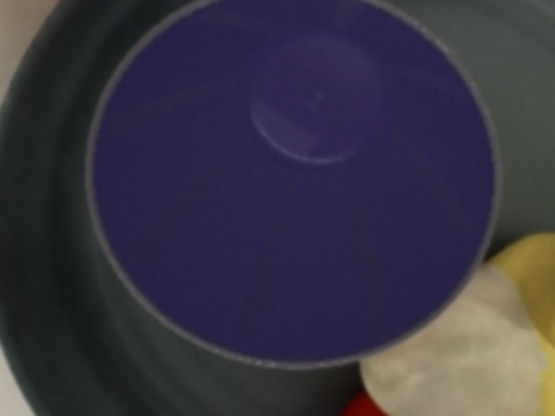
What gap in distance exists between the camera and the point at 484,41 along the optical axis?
6.59 inches

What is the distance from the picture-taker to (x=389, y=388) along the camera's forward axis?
147 millimetres

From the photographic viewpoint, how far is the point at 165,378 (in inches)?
9.13

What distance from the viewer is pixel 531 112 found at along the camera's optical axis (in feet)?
0.57

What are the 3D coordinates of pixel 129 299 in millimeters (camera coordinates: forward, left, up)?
(220, 53, -31)

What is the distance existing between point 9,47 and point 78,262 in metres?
0.08

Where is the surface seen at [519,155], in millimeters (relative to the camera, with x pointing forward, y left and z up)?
(181, -82, 18)

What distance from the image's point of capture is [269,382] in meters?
0.23

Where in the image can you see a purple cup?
(362, 141)

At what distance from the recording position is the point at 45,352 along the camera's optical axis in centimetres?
20.4

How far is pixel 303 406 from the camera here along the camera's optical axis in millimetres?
232

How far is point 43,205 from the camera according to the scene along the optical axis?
0.19 meters
